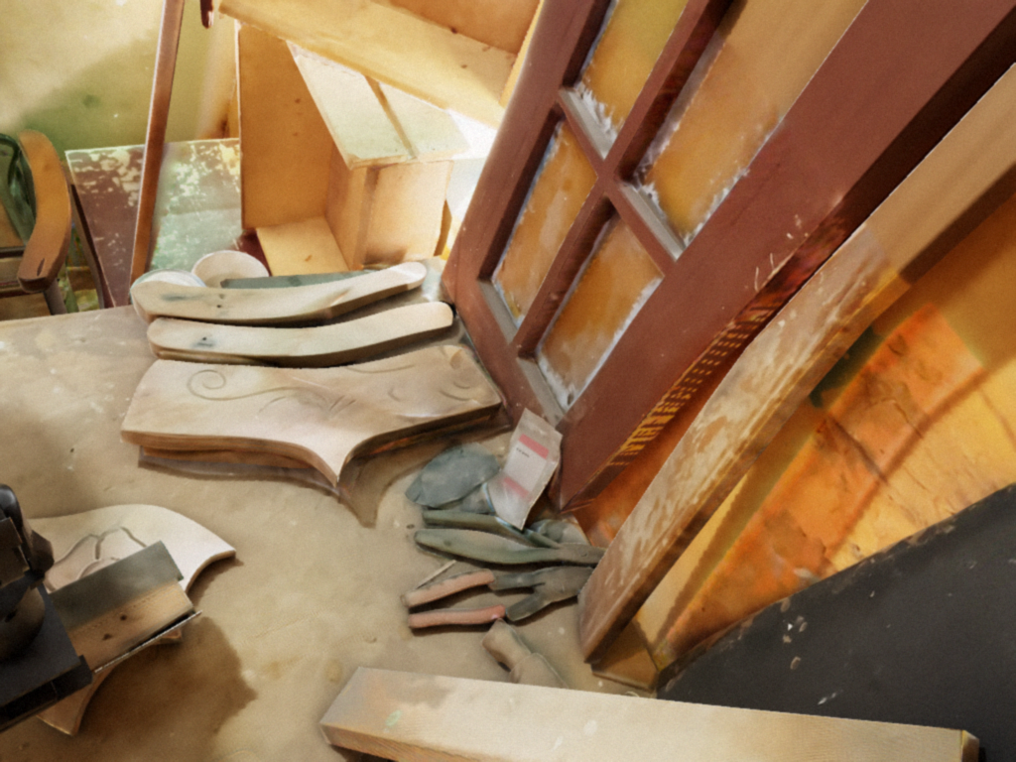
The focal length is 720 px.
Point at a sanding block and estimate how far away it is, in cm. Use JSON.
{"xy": [138, 615], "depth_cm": 56.2}
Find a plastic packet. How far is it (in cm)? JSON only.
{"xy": [521, 488], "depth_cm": 78.1}
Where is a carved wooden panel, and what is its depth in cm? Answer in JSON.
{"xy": [332, 411], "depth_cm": 76.1}
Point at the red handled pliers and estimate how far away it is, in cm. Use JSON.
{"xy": [546, 579], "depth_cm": 74.5}
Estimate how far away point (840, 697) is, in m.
0.443
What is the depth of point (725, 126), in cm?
53.1
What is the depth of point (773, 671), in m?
0.533
